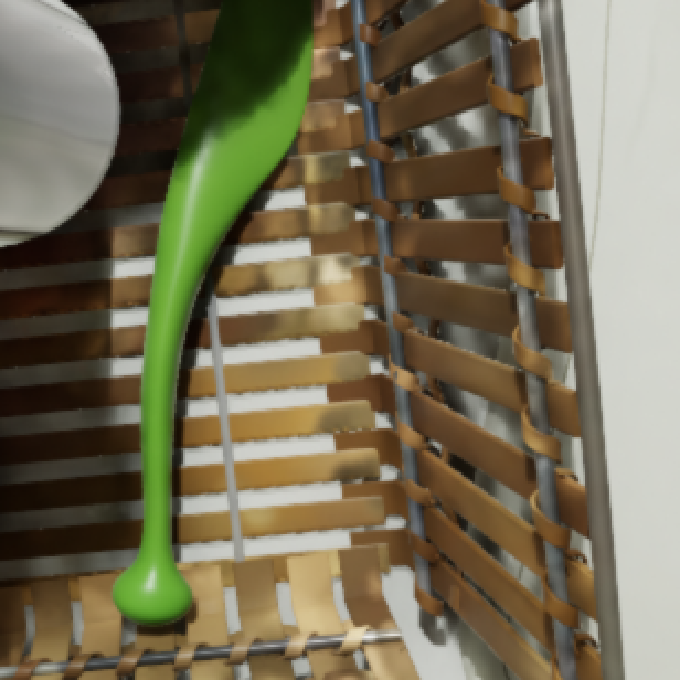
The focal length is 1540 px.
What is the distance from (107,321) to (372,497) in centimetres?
7.8

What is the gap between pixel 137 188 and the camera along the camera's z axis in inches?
14.62

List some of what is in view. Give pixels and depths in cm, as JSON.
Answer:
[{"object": "green knife", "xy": [239, 129], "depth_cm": 35.9}]

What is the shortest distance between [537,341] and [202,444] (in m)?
0.116

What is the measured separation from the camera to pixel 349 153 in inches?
14.49

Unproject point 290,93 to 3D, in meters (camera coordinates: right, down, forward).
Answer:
(-0.012, -0.057, 0.363)

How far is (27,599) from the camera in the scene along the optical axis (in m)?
0.381

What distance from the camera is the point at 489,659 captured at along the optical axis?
0.368m

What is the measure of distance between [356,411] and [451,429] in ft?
0.138

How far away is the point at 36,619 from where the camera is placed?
1.248ft

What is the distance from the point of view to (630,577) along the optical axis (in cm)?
36.3

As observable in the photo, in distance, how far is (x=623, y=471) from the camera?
14.22 inches

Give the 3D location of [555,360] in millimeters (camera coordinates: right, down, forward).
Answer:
(49, 5, 361)

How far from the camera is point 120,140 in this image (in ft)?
1.218
